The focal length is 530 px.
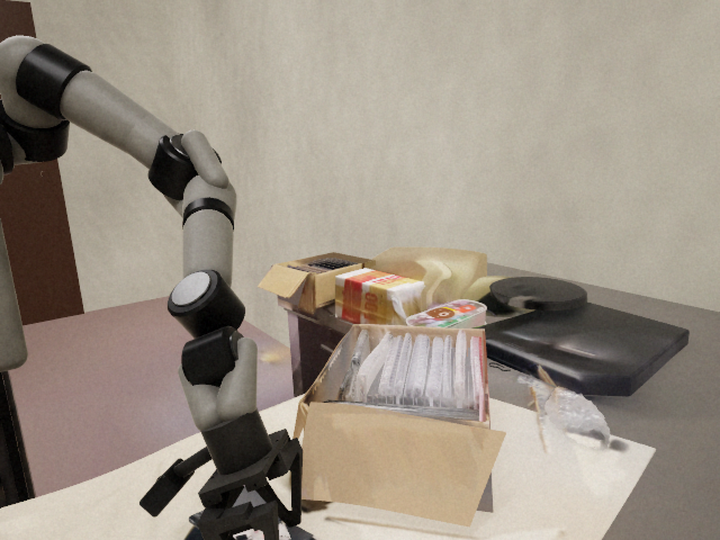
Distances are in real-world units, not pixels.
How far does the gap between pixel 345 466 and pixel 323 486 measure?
0.035 metres

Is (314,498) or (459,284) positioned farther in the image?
(459,284)

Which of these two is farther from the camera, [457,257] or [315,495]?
[457,257]

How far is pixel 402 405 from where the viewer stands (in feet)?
2.214

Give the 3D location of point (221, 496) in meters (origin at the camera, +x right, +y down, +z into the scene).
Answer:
(-0.125, 0.204, 0.481)

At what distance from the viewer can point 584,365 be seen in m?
0.872

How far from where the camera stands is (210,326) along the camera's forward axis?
0.549m

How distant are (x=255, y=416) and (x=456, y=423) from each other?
0.216m

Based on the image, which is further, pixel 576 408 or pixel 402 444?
pixel 576 408

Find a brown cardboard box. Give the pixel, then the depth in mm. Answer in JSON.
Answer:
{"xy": [291, 282], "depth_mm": 1253}

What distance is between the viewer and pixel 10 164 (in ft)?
2.606

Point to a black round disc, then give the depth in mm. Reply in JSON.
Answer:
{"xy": [518, 298], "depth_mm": 1138}

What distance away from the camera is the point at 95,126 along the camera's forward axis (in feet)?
2.460

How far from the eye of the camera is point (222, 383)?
521mm

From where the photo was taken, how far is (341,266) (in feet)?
4.416

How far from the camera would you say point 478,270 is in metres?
1.391

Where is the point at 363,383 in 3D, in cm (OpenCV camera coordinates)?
(0.5, 14.6, 69.0)

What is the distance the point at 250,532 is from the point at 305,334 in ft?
2.777

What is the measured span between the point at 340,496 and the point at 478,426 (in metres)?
0.172
